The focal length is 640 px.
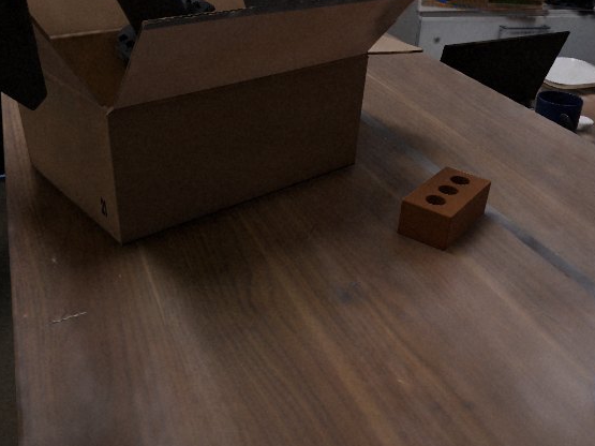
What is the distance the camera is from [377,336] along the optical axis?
50.2 centimetres

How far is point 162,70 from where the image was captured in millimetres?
506

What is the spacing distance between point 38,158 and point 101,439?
1.266 feet

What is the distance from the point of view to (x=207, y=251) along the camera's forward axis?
1.943ft

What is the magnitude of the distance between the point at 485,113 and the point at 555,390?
0.570 meters

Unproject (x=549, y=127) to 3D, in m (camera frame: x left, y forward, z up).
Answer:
(-0.360, 0.912, 0.137)

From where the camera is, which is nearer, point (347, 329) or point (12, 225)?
point (347, 329)

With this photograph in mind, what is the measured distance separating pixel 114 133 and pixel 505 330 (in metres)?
0.360

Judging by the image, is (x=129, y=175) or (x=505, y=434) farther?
(x=129, y=175)

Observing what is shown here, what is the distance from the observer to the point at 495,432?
424 mm

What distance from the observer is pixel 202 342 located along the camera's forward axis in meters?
0.485

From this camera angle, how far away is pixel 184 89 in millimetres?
554

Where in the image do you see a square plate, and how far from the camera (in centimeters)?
[577,69], 172.7 centimeters

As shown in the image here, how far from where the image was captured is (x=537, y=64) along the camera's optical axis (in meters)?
1.388

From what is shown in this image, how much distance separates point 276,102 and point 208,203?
121 millimetres

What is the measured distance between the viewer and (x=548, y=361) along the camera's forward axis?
0.487 m

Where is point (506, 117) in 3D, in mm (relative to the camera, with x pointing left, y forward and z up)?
(-306, 936, 155)

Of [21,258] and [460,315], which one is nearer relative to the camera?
[460,315]
